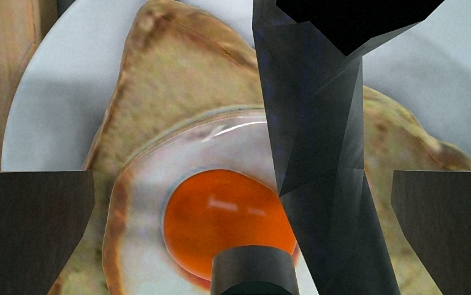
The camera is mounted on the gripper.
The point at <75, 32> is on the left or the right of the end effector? Left.
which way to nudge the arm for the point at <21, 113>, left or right Left.
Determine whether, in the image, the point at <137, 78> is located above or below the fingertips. Above.
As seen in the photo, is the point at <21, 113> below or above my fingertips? Above.
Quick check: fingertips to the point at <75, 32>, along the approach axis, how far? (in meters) Approx. 0.019 m.
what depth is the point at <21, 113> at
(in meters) Approx. 0.178 m.
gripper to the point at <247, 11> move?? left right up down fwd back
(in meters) Right 0.001 m, up 0.045 m, forward 0.021 m.
